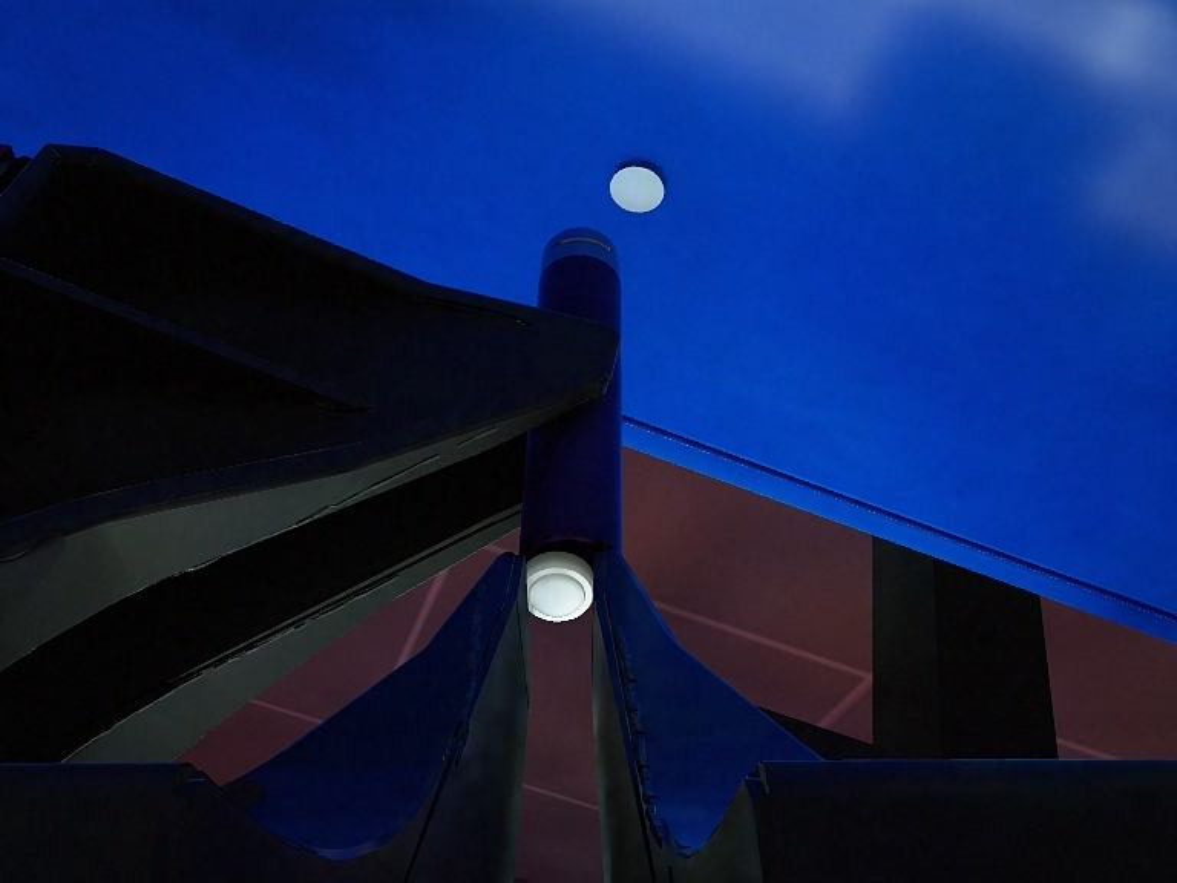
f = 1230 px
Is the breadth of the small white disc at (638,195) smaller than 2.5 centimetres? yes
